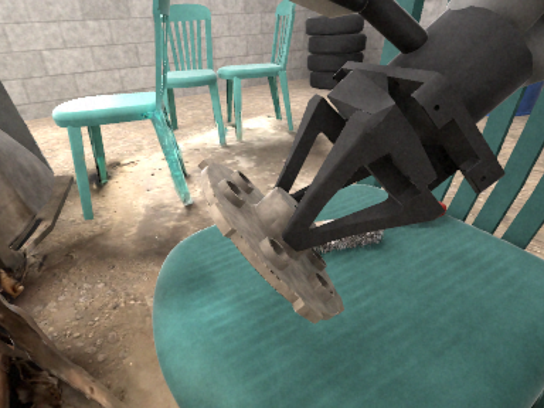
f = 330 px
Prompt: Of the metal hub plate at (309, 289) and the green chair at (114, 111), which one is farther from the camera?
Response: the green chair

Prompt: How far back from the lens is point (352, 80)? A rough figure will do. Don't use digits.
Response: nineteen centimetres

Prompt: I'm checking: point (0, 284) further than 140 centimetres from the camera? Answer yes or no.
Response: no

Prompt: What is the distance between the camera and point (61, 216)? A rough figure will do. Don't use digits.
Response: one hundred twenty-six centimetres

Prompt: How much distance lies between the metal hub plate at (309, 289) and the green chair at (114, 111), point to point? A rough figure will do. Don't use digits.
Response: one hundred seventeen centimetres

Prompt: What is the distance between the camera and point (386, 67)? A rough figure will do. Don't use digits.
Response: seventeen centimetres

